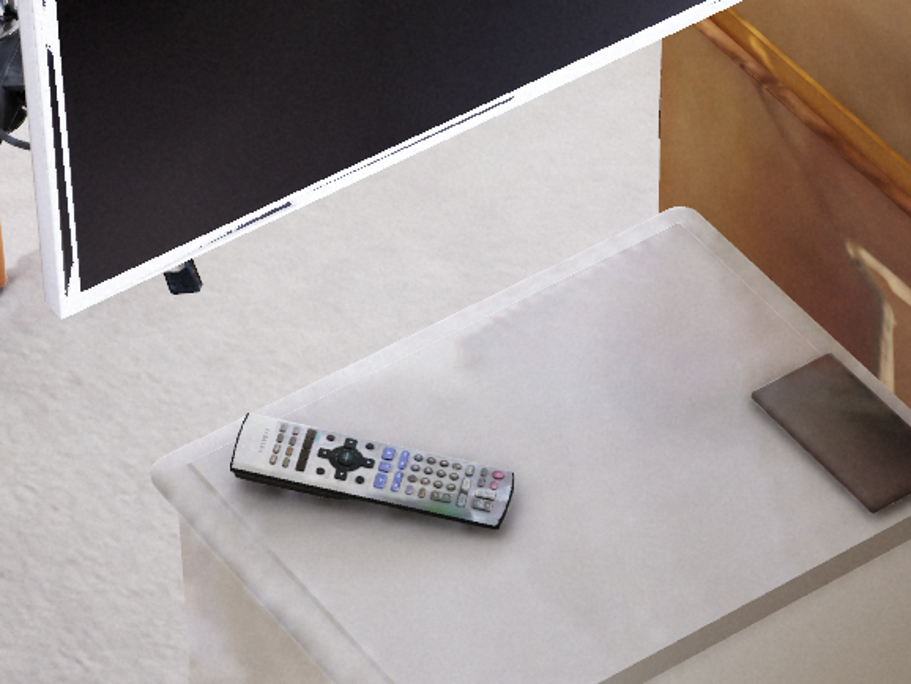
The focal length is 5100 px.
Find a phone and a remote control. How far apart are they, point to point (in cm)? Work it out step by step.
Phone: at (877, 457), depth ~ 350.2 cm
Remote control: at (341, 478), depth ~ 345.5 cm
Offset across the image ~ 36.6 cm
Depth offset = 350.2 - 345.5 = 4.7 cm
Total distance = sqrt(offset across the image**2 + depth offset**2) = sqrt(36.6**2 + 4.7**2) = 36.9 cm
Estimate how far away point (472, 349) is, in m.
3.588
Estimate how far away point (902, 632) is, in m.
3.562
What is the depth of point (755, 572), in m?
3.433
